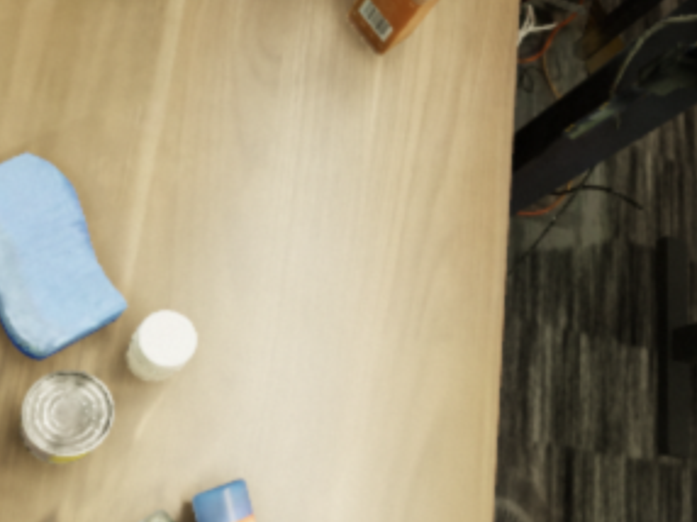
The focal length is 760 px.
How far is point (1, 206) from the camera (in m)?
0.445
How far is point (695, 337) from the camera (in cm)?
200.5
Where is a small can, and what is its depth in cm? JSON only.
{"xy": [74, 413], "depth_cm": 40.5}
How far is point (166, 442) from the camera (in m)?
0.482
